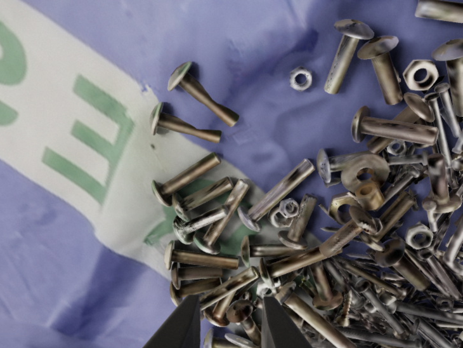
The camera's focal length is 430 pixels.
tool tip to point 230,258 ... 0.065 meters
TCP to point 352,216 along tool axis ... 0.043 meters
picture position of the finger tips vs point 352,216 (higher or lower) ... lower
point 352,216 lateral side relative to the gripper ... right
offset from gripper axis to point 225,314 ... left by 0.003 meters, down by 0.055 meters
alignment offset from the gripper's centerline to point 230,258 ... left by 0.001 meters, down by 0.025 meters
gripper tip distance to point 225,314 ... 0.081 meters
